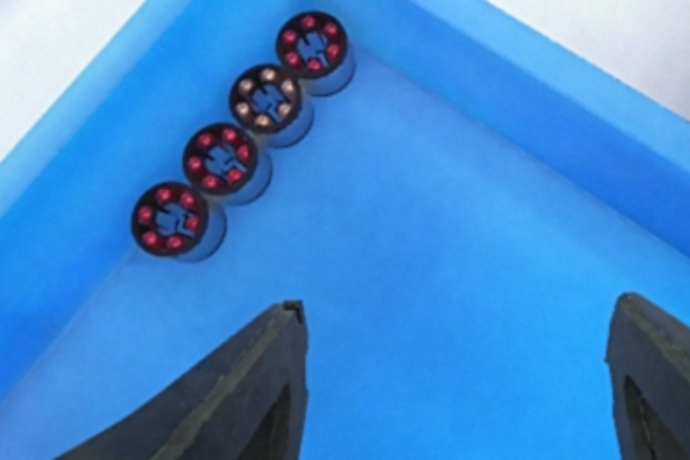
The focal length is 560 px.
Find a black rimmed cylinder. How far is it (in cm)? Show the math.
Location: (339, 53)
Edge pixels: (288, 20), (347, 84)
Apparent size = √((347 − 288)² + (84 − 20)²) = 87 px
True size ≈ 4.1 cm
Distance from the camera = focal length × true size ÷ apparent size = 560 × 4.1 ÷ 87 = 26.4 cm
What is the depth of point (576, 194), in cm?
26.7
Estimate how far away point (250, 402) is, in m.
0.073
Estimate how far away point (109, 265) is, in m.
0.269
